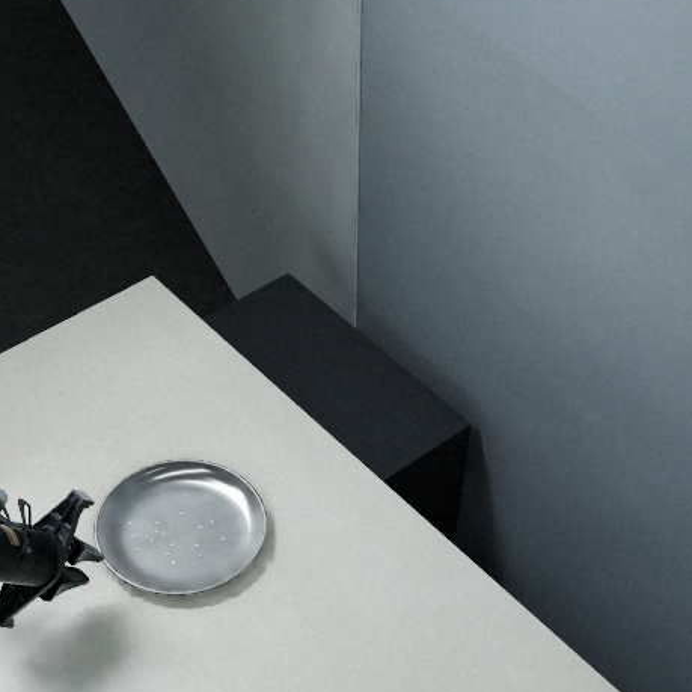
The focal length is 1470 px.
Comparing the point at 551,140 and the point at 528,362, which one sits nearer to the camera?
the point at 551,140

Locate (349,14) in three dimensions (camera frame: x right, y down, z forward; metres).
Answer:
(0.004, -0.469, 2.108)

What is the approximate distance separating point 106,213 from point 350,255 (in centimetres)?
105.6

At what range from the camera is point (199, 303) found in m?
3.072

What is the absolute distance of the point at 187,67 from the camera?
9.670 feet

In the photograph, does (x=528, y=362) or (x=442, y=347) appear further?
(x=442, y=347)

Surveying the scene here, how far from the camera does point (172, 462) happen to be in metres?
1.749

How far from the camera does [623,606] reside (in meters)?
2.014

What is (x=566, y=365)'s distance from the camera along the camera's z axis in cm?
188.1

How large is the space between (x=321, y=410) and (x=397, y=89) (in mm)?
480

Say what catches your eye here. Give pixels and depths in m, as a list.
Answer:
- silver metal plate (166, 554): 1.669 m

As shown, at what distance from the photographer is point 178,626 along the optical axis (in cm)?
160.3

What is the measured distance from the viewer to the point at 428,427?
2.112 m

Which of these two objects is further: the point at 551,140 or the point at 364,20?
the point at 364,20

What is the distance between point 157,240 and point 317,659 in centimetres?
177.0

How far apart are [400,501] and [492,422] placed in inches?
15.44

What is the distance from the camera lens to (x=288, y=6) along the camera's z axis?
2.326 meters

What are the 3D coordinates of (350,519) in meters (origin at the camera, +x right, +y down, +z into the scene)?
(0.005, 0.203, 1.718)
